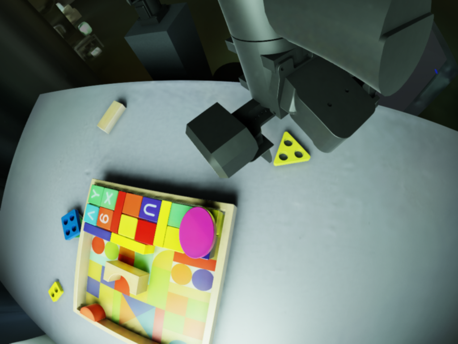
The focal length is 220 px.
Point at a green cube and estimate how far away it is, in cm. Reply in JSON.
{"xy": [108, 193], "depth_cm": 27.9}
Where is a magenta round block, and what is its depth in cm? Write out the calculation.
Position in the image: (196, 218)
Edges: (197, 206), (197, 258)
Size in pixels = 258 - 206 = 52 px
Actual size ~ 5.8 cm
Depth = focal length * actual size / size in pixels = 220 * 5.8 / 52 = 24.5 cm
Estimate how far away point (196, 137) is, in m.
0.171
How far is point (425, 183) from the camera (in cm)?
24.1
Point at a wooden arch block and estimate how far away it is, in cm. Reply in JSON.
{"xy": [141, 282], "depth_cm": 24.4}
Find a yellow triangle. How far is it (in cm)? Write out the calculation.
Position in the image: (289, 160)
Edges: (278, 147), (309, 159)
Size in pixels = sqrt((309 - 278)**2 + (159 - 147)**2) = 33 px
Actual size ~ 4.5 cm
Depth = focal length * actual size / size in pixels = 220 * 4.5 / 33 = 30.0 cm
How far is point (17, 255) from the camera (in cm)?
32.2
